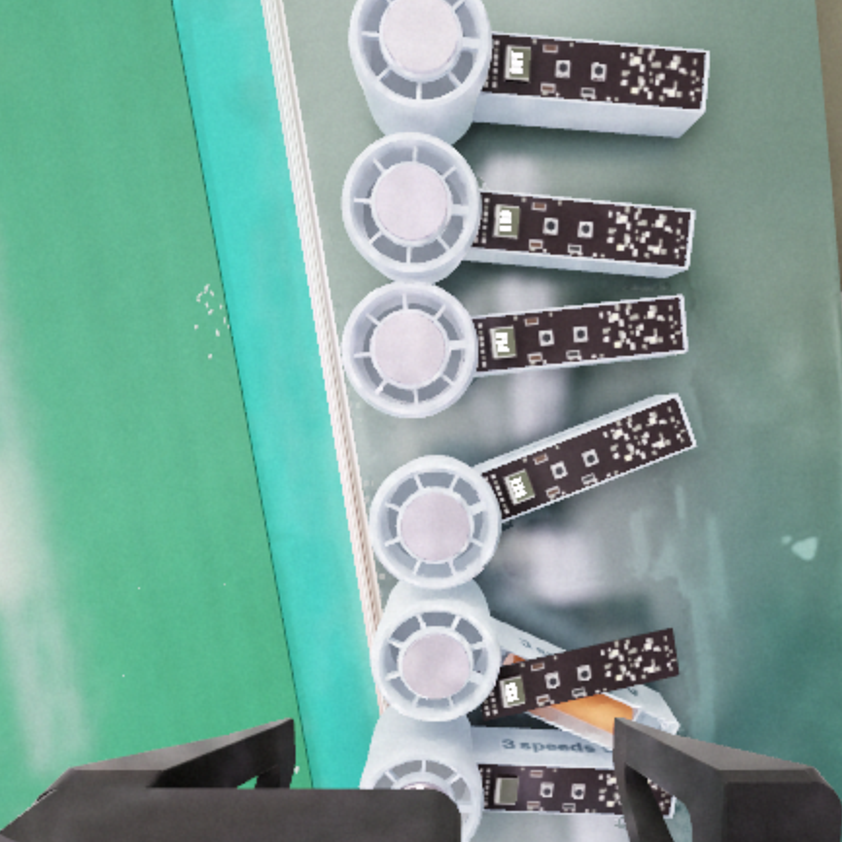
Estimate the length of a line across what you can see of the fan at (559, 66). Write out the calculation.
True size ~ 15.3 cm
Endpoints: (354, 66), (709, 66)
Size in the image = 709 - 354 = 355 px
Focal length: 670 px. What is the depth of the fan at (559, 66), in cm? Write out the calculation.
Distance = focal length * true size / size in the image = 670 * 15.3 / 355 = 28.9 cm
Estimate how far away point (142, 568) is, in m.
0.36
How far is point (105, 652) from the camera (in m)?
0.37
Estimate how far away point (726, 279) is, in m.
0.33
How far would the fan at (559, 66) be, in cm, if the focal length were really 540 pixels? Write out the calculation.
Distance = focal length * true size / size in the image = 540 * 15.3 / 355 = 23.3 cm
